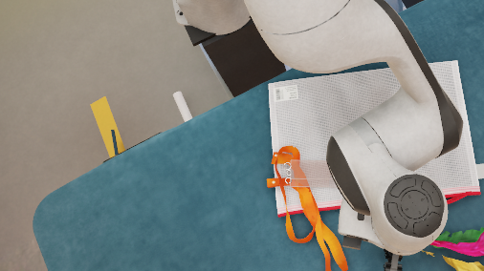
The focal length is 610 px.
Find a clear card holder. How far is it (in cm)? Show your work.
Position in the image: (311, 171)
Endpoints: (310, 160), (310, 187)
Apparent size = 187 − 160 = 27 px
Real size ≈ 4.6 cm
Depth = focal length × real size ÷ apparent size = 610 × 4.6 ÷ 27 = 103.9 cm
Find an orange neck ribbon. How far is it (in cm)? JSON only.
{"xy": [309, 203], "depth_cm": 104.9}
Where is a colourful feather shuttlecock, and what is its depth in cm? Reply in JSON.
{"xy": [478, 247], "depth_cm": 99.2}
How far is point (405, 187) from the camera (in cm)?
69.3
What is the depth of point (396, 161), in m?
0.75
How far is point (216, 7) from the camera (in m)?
1.11
